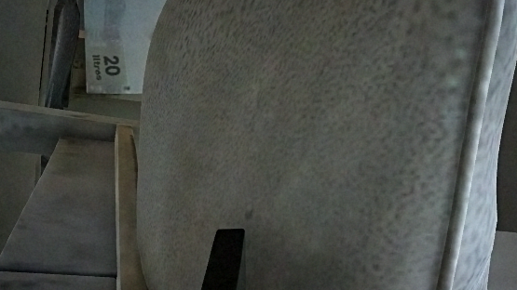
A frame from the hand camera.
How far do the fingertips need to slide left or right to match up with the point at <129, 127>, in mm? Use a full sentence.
The lateral move that lines the hand up with the point at <129, 127> is 141 mm to the left.
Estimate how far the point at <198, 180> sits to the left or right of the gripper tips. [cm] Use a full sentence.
The lateral move that lines the hand up with the point at <198, 180> is 5.9 cm to the left.
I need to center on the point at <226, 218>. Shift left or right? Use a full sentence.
From the hand's current position, the point at <226, 218> is to the left.
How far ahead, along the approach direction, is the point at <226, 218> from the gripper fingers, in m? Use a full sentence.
Looking down the gripper's axis, the fingertips are behind the point at <226, 218> by 0.009 m.
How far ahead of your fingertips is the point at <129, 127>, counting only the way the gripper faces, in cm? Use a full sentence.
The forward distance from the fingertips along the gripper's axis to the point at <129, 127> is 27.1 cm.
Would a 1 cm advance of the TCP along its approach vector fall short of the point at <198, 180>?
yes
